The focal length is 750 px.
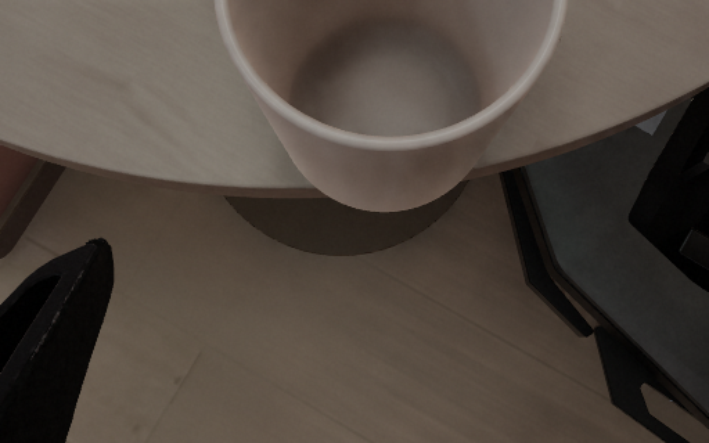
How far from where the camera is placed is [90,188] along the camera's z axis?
1042 mm

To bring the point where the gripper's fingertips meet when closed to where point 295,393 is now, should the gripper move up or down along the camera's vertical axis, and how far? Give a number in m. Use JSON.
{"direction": "down", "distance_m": 0.219}

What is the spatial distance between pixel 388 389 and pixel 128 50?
30.83 inches

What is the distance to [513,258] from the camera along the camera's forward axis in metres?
1.01

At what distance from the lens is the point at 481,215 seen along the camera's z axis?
1021mm

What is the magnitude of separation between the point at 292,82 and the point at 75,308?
0.15 meters

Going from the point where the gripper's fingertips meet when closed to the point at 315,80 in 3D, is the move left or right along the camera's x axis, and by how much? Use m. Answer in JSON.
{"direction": "left", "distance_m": 0.024}

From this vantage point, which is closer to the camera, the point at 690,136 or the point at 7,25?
the point at 7,25

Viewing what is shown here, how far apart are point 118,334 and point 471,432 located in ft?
1.60

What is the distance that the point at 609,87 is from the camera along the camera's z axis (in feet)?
0.84

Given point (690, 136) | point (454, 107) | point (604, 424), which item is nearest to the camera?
point (454, 107)

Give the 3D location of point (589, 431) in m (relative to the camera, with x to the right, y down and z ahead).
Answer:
(0.304, 0.272, 0.968)

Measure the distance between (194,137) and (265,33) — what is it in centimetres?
6.9

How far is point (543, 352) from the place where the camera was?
0.99 m

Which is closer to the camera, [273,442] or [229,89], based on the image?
[229,89]

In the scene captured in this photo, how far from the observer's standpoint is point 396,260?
101.3 centimetres

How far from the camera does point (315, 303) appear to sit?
1006mm

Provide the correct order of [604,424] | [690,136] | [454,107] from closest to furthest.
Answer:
[454,107] → [690,136] → [604,424]

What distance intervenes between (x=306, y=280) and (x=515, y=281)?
0.28 meters

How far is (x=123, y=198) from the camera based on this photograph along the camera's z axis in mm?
1038

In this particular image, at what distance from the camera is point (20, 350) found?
9.5cm

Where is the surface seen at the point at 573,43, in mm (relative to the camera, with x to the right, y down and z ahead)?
(76, -62, 260)

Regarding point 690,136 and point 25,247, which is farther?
point 25,247

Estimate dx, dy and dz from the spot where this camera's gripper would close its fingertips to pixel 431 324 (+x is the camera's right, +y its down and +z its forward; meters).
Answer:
(0.092, 0.129, 0.877)

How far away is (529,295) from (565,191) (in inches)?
10.84

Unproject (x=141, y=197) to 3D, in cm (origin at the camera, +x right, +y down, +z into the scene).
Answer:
(-29.5, -3.4, 103.8)

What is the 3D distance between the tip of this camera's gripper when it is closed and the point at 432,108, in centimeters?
14.0
